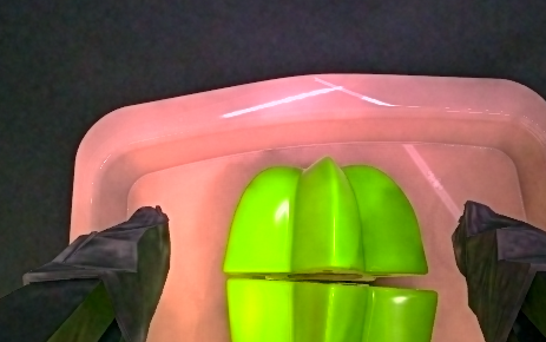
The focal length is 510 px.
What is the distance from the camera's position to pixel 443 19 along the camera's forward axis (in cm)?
17.4

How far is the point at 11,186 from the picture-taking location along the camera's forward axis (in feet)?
0.559

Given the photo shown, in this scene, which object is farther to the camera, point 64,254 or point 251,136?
point 251,136

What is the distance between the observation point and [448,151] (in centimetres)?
16.1

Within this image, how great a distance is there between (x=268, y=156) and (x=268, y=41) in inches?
1.65

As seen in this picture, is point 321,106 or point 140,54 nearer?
point 321,106

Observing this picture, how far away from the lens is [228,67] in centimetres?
17.5

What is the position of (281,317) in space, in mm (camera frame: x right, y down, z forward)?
(2, 35, 122)

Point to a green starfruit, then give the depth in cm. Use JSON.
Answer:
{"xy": [347, 221], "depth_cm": 11.5}

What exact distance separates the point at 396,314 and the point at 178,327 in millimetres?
69

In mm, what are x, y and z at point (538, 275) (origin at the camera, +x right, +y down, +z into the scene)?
(42, 17, 79)

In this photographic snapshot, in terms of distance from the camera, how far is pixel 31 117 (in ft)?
0.576

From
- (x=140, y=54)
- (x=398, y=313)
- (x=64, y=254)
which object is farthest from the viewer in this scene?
(x=140, y=54)

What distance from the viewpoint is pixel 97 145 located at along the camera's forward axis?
157mm

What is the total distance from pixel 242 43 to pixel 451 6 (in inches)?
2.93

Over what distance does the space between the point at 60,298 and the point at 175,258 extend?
0.269 ft

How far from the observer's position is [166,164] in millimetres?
164

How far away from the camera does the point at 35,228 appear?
0.547ft
